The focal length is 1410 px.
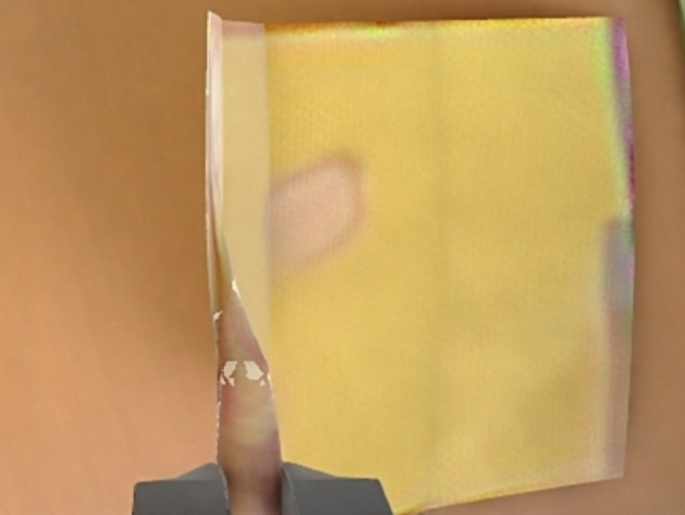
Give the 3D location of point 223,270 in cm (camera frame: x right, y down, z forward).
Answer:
(-2.0, 0.2, 23.1)

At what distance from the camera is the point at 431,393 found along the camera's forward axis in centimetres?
42.2

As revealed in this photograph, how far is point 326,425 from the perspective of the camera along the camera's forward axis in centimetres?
39.1

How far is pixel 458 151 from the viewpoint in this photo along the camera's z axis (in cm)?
41.4

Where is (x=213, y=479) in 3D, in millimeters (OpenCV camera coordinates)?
(-18, 31, 196)

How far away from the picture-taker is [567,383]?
1.455 ft

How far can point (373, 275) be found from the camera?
396 millimetres

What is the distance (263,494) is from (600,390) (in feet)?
0.825

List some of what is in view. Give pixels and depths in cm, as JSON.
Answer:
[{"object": "paper sheet", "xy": [492, 313], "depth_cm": 42.7}]

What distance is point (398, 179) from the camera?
1.309ft

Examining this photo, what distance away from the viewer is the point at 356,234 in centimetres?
38.9

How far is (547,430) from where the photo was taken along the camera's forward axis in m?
0.445

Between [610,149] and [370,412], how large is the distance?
0.111m
